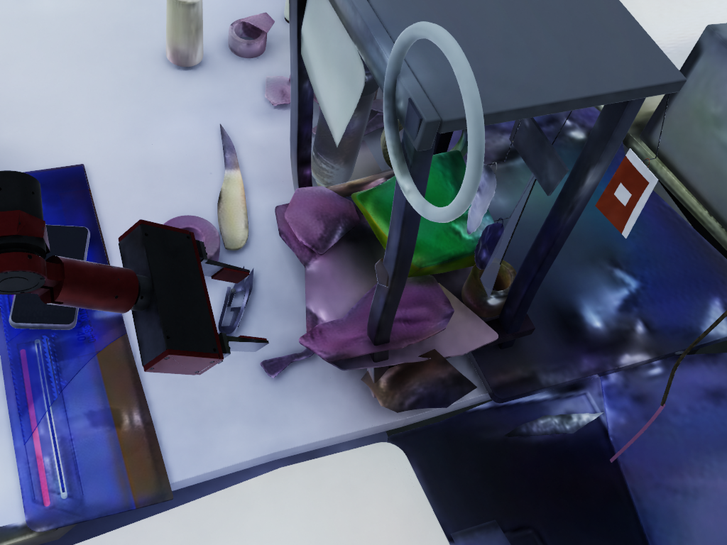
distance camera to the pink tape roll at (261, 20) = 53.4 inches
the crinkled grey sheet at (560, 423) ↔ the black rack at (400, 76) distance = 22.3 inches
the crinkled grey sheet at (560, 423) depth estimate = 41.7 inches
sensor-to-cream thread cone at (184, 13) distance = 48.4 inches
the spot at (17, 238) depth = 29.7 inches
